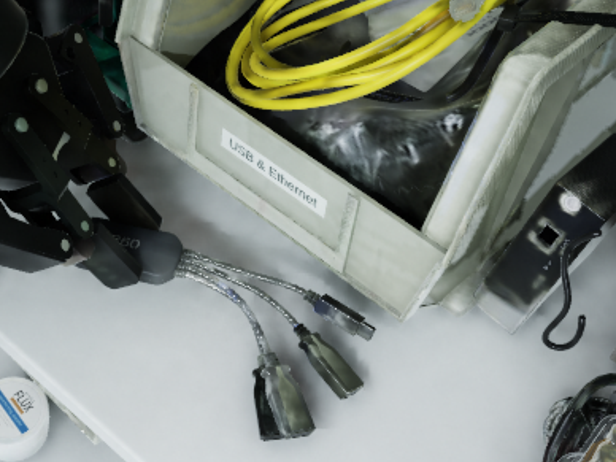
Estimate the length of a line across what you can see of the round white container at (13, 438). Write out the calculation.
True size ≈ 6.5 cm
Edges: (11, 376), (11, 461)
Size in the image = 461 - 376 = 85 px
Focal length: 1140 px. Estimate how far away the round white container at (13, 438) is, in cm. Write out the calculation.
Depth = focal length × true size / size in the image = 1140 × 6.5 / 85 = 87.2 cm
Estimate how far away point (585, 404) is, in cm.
52.5
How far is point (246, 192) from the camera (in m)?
0.568
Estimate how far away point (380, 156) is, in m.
0.522
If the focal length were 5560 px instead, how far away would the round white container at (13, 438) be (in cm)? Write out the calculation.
Depth = focal length × true size / size in the image = 5560 × 6.5 / 85 = 425.2 cm
